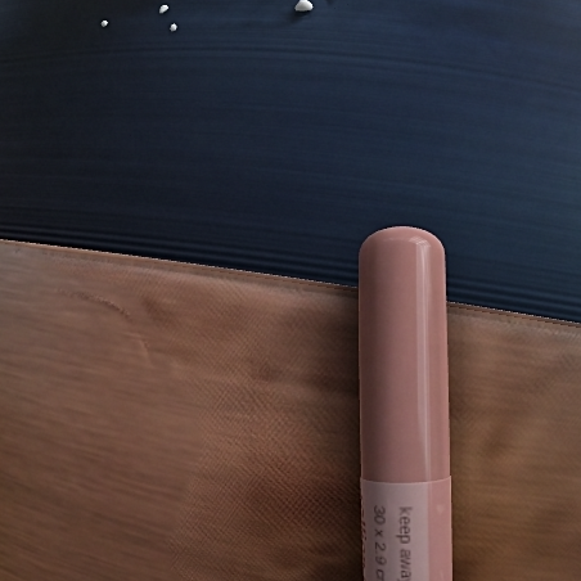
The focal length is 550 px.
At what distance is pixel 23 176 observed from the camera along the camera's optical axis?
26.8cm

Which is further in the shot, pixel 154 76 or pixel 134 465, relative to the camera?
pixel 154 76

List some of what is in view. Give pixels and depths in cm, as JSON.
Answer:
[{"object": "pink rolling pin", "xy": [415, 478], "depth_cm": 15.5}]

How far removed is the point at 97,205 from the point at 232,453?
0.134 metres

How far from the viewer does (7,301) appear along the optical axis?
9.10 inches

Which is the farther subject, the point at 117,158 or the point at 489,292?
the point at 117,158

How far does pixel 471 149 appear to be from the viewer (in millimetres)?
220

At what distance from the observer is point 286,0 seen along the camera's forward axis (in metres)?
0.255

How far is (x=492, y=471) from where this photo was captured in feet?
0.577

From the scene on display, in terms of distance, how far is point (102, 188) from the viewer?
0.835ft

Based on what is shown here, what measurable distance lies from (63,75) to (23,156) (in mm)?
48

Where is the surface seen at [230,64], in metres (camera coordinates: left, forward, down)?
(0.032, 0.253, -0.108)

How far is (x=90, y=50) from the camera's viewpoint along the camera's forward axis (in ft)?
0.902

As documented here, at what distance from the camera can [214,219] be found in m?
0.238

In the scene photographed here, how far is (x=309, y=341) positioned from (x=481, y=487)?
0.081 meters

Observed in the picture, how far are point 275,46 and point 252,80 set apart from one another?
2.1 cm

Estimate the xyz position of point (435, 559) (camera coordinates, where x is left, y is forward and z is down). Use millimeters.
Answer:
(-42, 151, 83)

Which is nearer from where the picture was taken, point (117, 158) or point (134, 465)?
point (134, 465)
